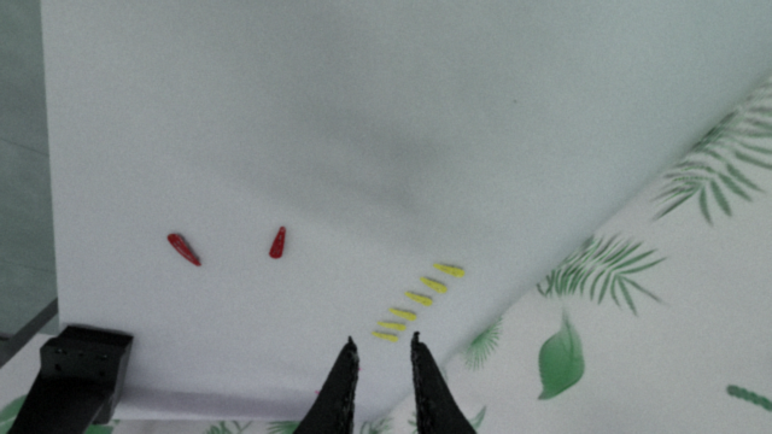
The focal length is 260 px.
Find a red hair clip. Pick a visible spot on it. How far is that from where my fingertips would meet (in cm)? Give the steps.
Where the fingertips would meet: pixel (385, 347), depth: about 11.3 cm
Red hair clip: pixel (171, 241), depth: about 25.2 cm
Ahead = object depth - fingertip depth = 25.2 - 11.3 = 13.9 cm
Right of the fingertips: about -20.8 cm
Down from the fingertips: about -3.3 cm
Total distance = sqrt(ahead^2 + right^2 + down^2) = sqrt(13.9^2 + (-20.8)^2 + (-3.3)^2) = 25.2 cm
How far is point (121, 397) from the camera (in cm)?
39.8
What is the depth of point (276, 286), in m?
0.308
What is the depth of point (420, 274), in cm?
32.6
